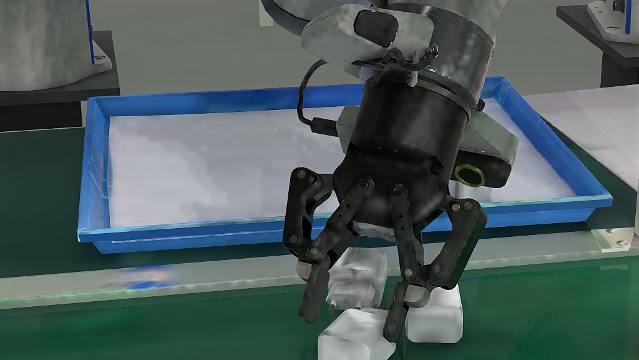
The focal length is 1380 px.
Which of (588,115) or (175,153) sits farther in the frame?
(588,115)

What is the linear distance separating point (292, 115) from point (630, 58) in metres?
0.432

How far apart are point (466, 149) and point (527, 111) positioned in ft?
1.087

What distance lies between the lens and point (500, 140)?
3.315ft

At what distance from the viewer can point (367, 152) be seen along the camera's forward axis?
95.8 cm

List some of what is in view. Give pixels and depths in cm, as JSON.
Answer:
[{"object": "blue tray", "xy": [242, 100], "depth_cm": 140.2}]

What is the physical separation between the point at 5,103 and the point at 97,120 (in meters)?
0.175

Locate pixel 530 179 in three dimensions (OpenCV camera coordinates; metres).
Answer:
(0.186, -0.001, 1.218)

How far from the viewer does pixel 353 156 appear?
967 millimetres

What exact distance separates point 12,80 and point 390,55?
0.666 m

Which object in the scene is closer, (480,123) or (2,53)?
(480,123)

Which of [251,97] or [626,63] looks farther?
[626,63]

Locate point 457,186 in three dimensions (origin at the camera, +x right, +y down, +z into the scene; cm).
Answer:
(11.5, 0.5, 114.8)

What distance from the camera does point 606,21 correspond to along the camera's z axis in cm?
168.2

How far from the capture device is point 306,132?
1338 millimetres

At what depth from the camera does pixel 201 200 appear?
1.179 m

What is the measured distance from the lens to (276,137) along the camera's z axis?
1.326 m

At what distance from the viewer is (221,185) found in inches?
47.67
